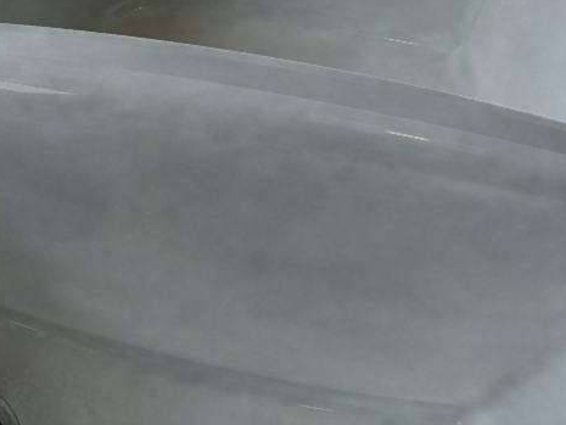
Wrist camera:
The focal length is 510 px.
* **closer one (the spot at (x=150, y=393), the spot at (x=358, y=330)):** The spot at (x=358, y=330).
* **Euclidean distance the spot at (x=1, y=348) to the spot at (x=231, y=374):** 178 mm.
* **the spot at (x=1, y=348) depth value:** 336 mm.
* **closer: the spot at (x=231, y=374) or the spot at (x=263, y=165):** The spot at (x=263, y=165).
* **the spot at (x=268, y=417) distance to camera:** 338 mm.
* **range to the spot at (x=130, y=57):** 160 mm.
